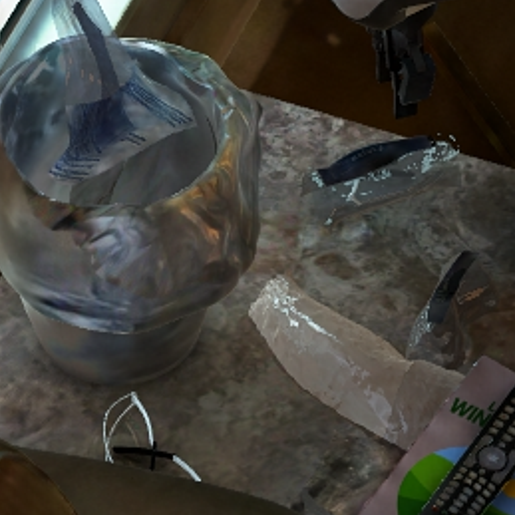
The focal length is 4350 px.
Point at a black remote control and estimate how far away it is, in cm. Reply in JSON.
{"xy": [500, 442], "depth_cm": 394.8}
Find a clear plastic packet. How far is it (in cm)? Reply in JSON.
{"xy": [462, 293], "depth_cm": 407.1}
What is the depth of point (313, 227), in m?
4.19
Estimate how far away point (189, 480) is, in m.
3.86
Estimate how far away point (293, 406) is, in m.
4.04
